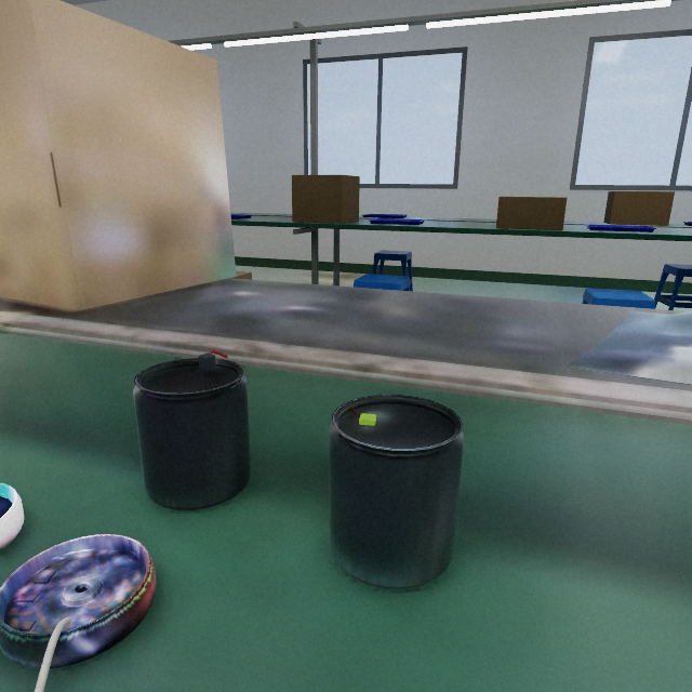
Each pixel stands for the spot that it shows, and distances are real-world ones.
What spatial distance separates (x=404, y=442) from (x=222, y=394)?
11.7cm

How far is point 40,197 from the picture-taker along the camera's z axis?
757mm

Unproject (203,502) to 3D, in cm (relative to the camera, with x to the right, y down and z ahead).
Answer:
(-8.4, 9.3, 30.1)

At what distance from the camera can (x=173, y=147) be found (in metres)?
0.919

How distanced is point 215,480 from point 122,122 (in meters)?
0.732

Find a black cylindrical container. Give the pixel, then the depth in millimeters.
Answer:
(171, 418), 283 millimeters

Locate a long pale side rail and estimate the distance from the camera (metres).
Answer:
[162, 341], 0.624 metres

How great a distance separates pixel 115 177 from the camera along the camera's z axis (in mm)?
813

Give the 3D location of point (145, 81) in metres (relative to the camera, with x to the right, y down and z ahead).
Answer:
(-0.335, -0.442, 0.845)

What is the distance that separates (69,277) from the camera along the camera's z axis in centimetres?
77.8

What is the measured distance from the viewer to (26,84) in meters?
0.704

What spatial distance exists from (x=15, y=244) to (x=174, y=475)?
724mm

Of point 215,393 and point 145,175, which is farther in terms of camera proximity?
point 145,175

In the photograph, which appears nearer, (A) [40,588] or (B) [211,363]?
(A) [40,588]

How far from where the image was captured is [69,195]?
74.6cm

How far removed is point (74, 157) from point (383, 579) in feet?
2.497

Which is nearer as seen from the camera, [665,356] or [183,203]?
[665,356]

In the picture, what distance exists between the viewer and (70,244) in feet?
2.489

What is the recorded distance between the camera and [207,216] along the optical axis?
1.021 meters
